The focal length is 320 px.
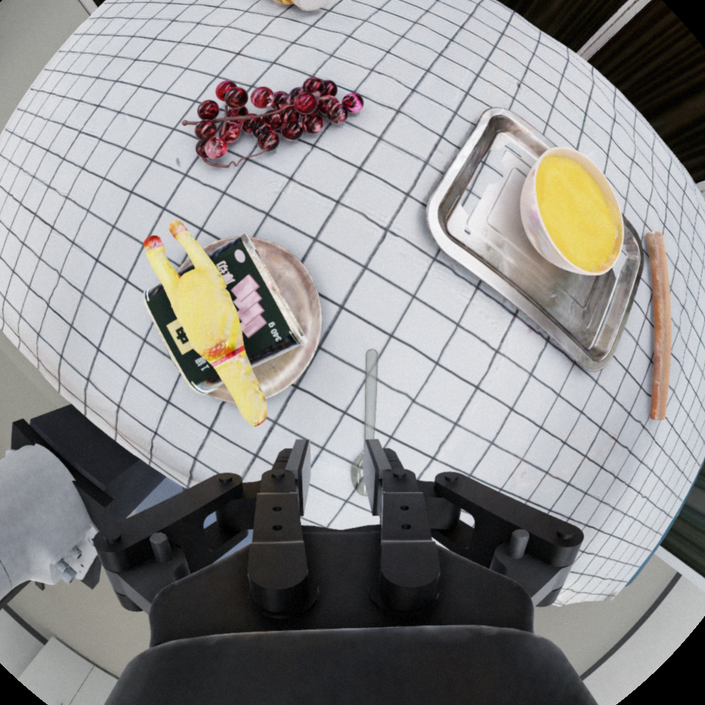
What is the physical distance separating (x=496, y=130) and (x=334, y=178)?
17.8 centimetres

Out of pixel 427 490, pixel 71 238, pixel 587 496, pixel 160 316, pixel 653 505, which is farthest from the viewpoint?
pixel 653 505

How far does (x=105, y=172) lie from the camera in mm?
226

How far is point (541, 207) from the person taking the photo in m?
0.218

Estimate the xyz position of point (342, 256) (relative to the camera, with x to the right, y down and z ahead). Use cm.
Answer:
(-0.8, -7.9, 25.8)

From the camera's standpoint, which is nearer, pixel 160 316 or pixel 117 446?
pixel 160 316

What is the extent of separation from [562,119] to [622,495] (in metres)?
0.502

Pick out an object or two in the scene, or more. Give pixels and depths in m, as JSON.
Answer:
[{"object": "dark red grapes", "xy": [328, 104], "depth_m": 0.220}, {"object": "spoon", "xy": [371, 361], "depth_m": 0.267}, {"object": "brown rolling pin", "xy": [658, 378], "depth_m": 0.284}, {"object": "yellow rubber chicken", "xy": [214, 332], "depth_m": 0.179}, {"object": "silver metal tray", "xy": [499, 254], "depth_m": 0.265}]

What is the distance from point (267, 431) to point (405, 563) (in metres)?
0.232

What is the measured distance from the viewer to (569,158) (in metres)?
0.214

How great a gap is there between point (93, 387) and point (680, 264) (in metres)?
0.764

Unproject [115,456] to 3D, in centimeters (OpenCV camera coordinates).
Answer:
(-30.1, 14.1, 32.2)

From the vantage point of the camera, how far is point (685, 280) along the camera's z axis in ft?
0.954

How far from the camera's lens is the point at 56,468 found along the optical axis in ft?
0.776

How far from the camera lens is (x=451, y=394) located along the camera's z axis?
0.278 metres

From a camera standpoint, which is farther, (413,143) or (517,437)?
(517,437)

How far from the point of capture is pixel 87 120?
21.4 cm

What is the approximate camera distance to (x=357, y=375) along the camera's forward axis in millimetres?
270
